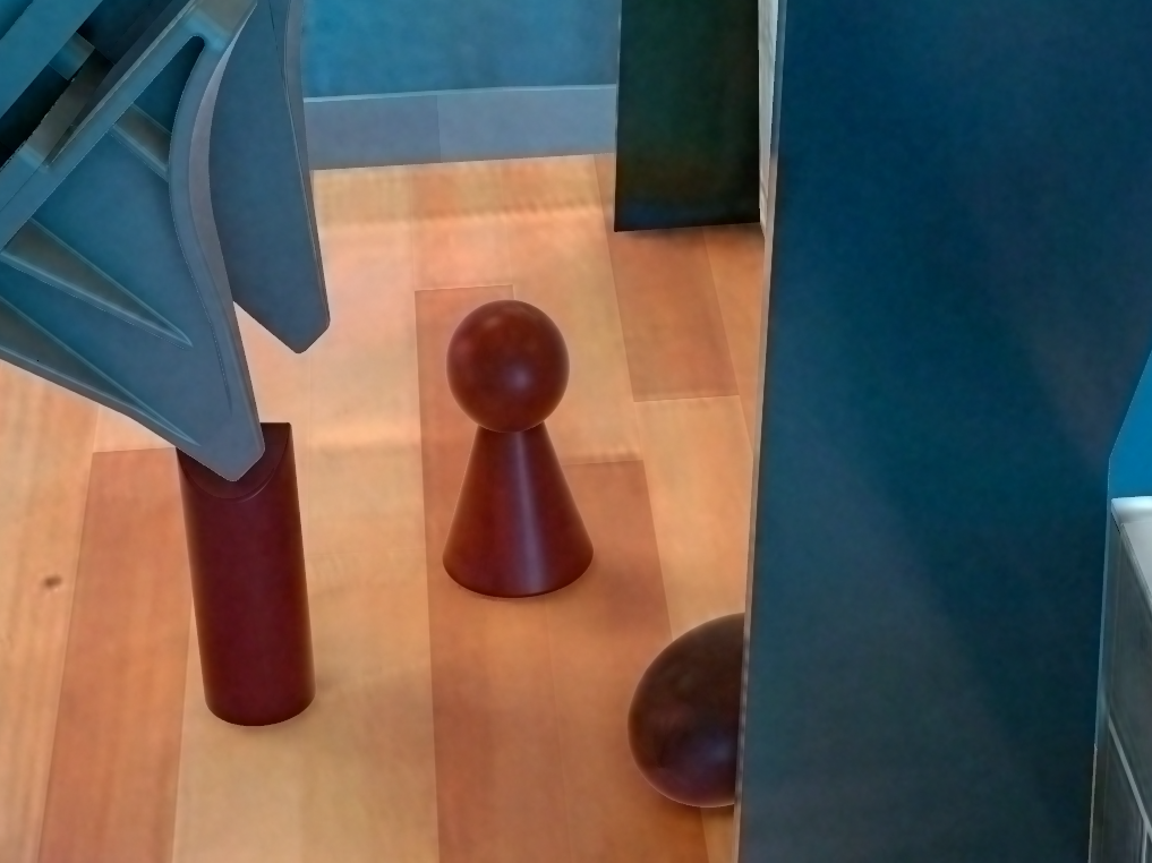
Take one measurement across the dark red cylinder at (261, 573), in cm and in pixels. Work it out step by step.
Actual size ≈ 2.7 cm
Opposite edges: (191, 582), (305, 569)
Size in pixels = √((305 - 191)² + (582 - 569)²) = 115 px
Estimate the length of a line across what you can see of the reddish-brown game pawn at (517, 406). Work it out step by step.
Actual size ≈ 7.7 cm
Opposite edges: (517, 300), (517, 597)
Size in pixels = 597 - 300 = 297 px
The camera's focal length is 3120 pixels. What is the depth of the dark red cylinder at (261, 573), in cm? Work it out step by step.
Distance = focal length × actual size / size in pixels = 3120 × 2.7 / 115 = 73.3 cm
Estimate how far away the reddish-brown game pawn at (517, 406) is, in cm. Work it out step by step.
Distance = focal length × actual size / size in pixels = 3120 × 7.7 / 297 = 80.9 cm
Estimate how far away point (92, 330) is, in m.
0.679
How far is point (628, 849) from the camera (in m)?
0.698
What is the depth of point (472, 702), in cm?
74.9
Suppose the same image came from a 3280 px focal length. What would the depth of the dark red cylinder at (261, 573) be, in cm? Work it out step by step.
Distance = focal length × actual size / size in pixels = 3280 × 2.7 / 115 = 77.0 cm
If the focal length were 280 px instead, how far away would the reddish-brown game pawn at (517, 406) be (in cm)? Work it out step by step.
Distance = focal length × actual size / size in pixels = 280 × 7.7 / 297 = 7.3 cm
